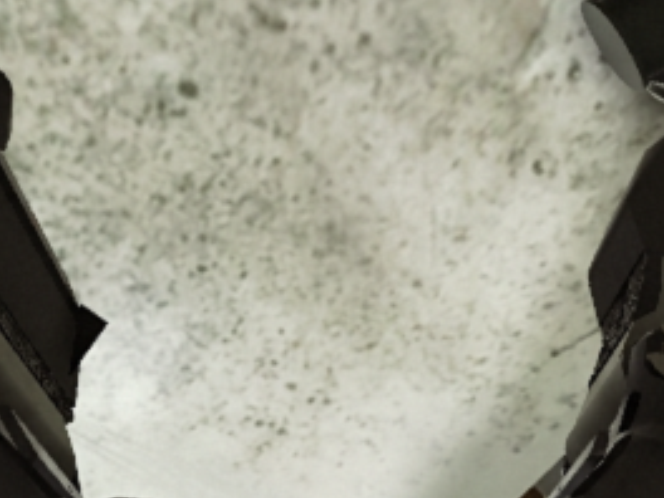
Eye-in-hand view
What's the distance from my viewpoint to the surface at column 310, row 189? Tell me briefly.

It's about 22.1 centimetres away.

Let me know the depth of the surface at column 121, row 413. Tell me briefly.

26.5 centimetres.

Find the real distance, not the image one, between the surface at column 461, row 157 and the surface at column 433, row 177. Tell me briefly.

It's about 1.1 centimetres.

